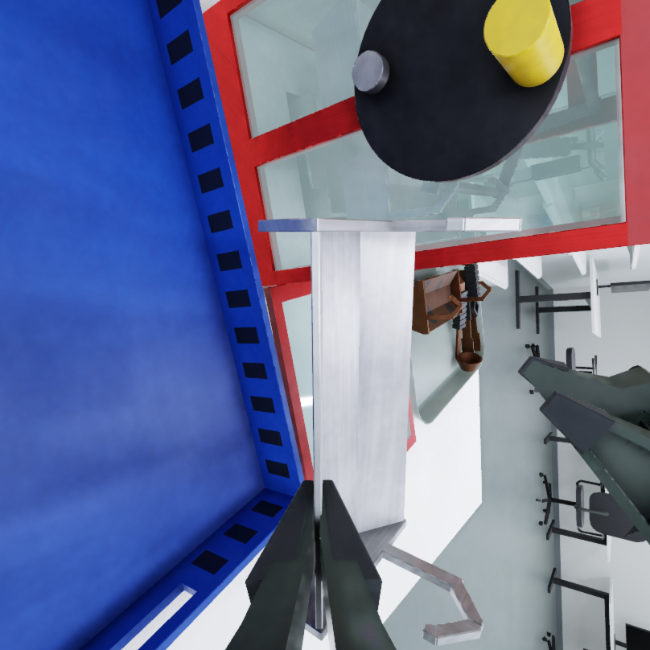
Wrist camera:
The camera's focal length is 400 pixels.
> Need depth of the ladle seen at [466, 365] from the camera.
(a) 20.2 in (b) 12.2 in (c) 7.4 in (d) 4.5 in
(a)
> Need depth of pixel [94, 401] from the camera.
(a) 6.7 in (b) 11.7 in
(a)
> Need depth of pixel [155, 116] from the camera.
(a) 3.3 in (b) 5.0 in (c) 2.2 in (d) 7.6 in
(d)
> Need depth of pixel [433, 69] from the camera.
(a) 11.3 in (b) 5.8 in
(b)
